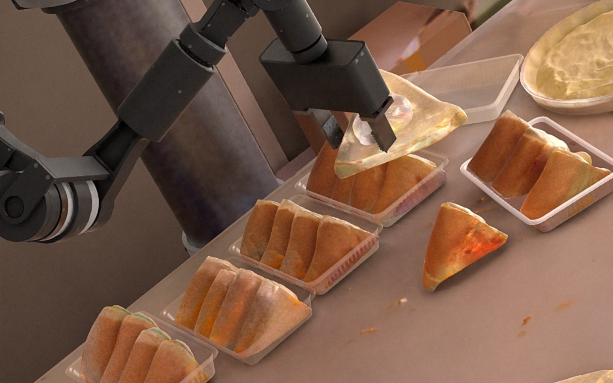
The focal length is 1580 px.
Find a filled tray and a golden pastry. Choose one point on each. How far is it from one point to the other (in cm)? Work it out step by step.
Filled tray: at (172, 308), depth ≈ 201.6 cm
Golden pastry: at (453, 249), depth ≈ 181.0 cm
Difference in the image plane ≈ 34.8 cm
Depth difference = 201.6 − 181.0 = 20.6 cm
Straight-line distance = √(difference in the image plane² + depth difference²) = √(34.8² + 20.6²) = 40.4 cm
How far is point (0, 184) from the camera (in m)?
1.666
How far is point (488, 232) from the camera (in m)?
1.824
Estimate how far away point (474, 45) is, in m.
2.323
